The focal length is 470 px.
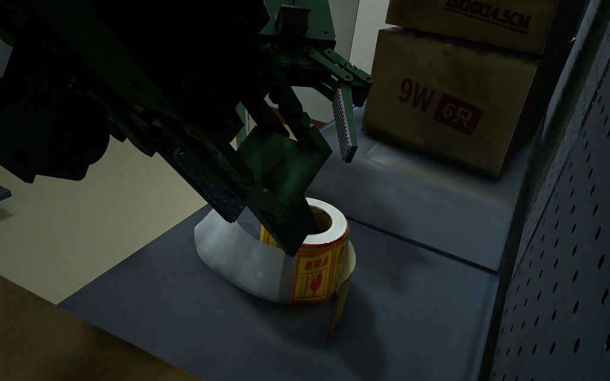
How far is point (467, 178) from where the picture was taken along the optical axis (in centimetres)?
59.2

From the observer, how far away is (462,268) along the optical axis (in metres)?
0.43

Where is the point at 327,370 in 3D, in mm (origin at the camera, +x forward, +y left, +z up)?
(311, -15, -118)

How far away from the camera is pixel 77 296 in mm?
340

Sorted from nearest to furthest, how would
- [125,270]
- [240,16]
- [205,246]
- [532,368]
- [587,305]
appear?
[240,16] → [587,305] → [532,368] → [125,270] → [205,246]

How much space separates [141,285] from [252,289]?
3.29 inches

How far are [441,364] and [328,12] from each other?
13.45 inches

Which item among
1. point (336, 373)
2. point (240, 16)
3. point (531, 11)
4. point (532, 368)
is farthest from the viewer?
point (531, 11)

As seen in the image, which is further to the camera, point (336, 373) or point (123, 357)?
point (336, 373)

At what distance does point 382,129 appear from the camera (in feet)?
2.15

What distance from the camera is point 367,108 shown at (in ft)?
2.15

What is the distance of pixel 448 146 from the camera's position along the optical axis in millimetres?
609

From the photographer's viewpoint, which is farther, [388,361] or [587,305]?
[388,361]

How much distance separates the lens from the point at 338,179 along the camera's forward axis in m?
0.55

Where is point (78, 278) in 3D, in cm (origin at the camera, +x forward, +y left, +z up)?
(183.7, 87.8, -34.3)

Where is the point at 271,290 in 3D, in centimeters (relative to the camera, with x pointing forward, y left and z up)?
(35.5, 2.5, -7.5)

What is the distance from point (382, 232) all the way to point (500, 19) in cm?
27.6

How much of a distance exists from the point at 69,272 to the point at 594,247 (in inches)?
78.04

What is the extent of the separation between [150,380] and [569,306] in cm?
18.1

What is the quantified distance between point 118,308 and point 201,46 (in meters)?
0.27

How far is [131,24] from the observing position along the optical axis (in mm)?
97

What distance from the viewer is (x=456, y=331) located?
14.10 inches

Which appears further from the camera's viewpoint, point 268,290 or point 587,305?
point 268,290
